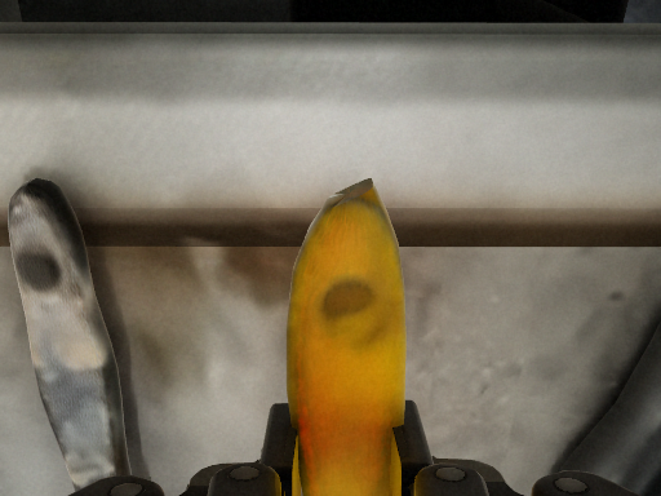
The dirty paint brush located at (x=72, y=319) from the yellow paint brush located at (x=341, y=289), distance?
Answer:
7.6 cm
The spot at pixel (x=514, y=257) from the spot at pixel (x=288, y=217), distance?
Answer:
5.9 cm
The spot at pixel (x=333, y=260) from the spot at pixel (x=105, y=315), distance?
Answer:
8.7 cm
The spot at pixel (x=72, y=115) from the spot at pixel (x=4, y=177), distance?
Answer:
2.3 cm
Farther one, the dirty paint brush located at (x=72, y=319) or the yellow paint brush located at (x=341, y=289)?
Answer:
the dirty paint brush
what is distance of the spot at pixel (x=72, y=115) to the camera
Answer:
15.1 cm
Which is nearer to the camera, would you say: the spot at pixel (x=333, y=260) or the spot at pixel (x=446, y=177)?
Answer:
the spot at pixel (x=333, y=260)
